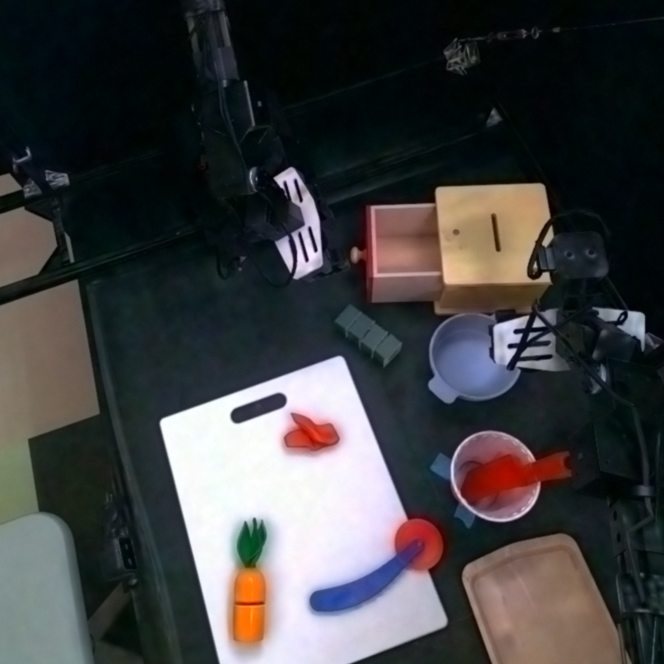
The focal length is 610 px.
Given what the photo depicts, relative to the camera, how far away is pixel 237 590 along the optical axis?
75.0 centimetres

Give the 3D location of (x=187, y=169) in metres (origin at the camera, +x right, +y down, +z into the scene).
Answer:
(-0.235, -0.264, 0.970)

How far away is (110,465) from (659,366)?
0.757 m

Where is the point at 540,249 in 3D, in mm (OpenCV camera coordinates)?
(200, -80, 598)

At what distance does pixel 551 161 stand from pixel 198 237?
55.9cm

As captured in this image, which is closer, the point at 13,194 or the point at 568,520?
the point at 568,520

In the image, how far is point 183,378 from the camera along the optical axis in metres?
0.885

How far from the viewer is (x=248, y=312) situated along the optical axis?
91.8cm

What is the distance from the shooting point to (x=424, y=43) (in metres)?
1.022

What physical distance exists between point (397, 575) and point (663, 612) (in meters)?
0.402

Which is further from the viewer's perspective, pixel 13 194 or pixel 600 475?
pixel 13 194

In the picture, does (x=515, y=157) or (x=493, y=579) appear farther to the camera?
(x=515, y=157)

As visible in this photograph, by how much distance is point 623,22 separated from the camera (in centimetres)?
66.5

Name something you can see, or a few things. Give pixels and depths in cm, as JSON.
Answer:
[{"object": "toy knife", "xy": [480, 486], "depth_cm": 78.7}, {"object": "beige tray", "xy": [552, 590], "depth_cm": 77.8}, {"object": "orange toy carrot", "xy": [253, 587], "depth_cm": 74.7}, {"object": "toy pizza cutter", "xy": [410, 536], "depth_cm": 79.4}]

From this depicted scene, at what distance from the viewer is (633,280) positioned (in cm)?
85.4

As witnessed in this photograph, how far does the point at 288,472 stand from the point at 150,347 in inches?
10.87

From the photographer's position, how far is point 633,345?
565 millimetres

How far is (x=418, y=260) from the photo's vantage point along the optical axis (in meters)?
0.924
